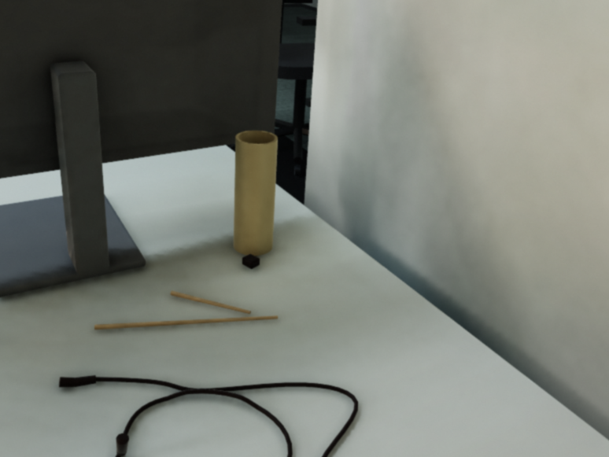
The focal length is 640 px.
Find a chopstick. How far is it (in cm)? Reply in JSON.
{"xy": [100, 326], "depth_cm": 59.1}
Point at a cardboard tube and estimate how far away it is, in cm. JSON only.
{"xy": [256, 161], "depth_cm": 68.2}
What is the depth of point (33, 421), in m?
0.487
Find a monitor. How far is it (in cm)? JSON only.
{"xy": [147, 38], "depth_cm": 65.6}
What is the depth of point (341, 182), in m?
0.848
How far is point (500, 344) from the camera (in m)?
0.630
